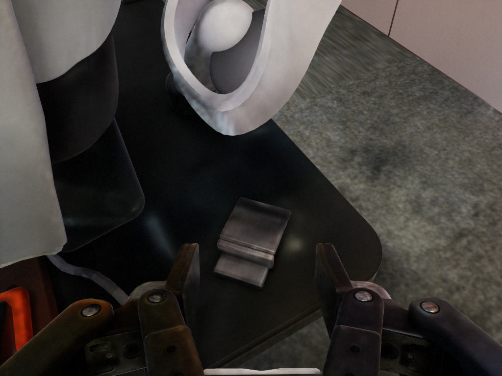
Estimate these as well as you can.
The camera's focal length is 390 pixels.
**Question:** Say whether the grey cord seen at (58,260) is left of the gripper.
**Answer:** Yes.

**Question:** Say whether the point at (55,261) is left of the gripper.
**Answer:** Yes.

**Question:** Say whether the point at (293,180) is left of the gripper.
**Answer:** No.

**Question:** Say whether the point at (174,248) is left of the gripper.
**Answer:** Yes.

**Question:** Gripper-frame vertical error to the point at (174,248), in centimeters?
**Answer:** 2.2 cm down.

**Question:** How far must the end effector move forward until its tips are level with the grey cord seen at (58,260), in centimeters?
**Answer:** Approx. 3.5 cm.

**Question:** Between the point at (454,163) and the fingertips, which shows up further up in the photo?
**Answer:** The point at (454,163).

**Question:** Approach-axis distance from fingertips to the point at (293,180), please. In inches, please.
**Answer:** Approx. 3.7 in.

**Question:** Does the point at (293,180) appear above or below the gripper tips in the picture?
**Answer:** Above.

